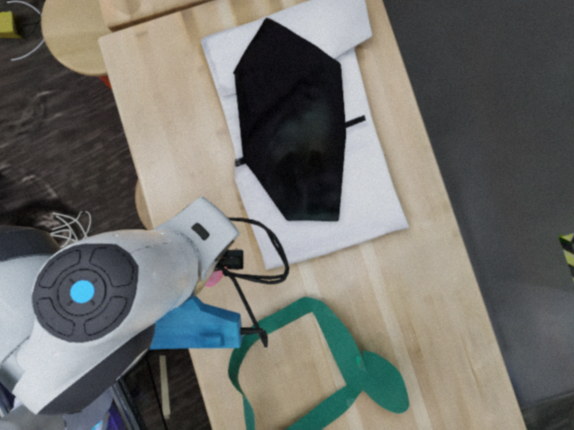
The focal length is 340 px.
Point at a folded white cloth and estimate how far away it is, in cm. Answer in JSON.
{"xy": [343, 22], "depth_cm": 69.7}
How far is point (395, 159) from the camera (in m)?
0.705
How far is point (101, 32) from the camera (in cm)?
103.6
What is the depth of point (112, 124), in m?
1.749
